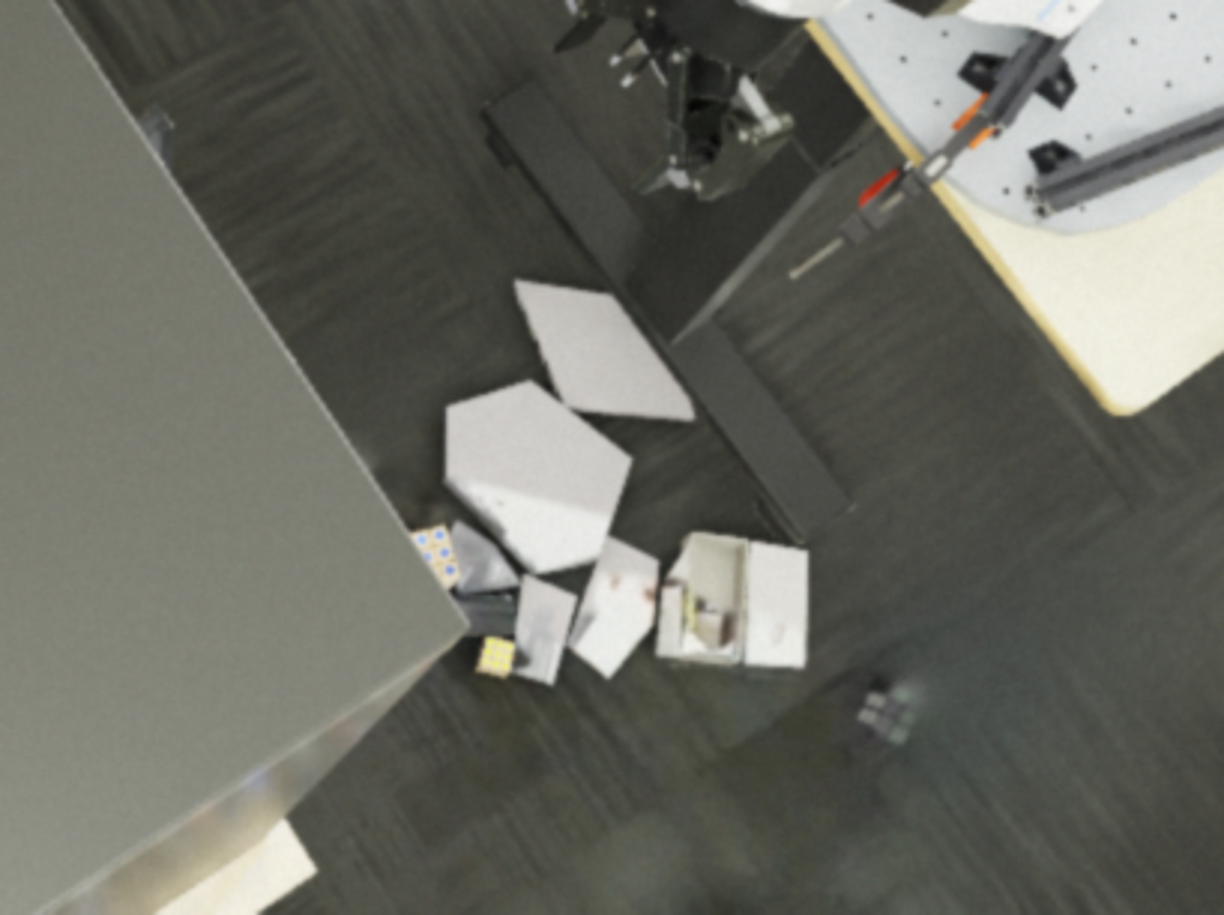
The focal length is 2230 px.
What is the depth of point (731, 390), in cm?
236.8
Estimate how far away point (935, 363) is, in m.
2.51
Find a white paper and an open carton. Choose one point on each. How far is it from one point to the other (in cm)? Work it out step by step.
White paper: pixel (620, 584), depth ≈ 237.6 cm
Open carton: pixel (719, 626), depth ≈ 237.4 cm
Difference across the image ≈ 11.4 cm
Depth difference = 237.6 − 237.4 = 0.2 cm
Straight-line distance = √(difference across the image² + depth difference²) = √(11.4² + 0.2²) = 11.4 cm
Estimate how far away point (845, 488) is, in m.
2.45
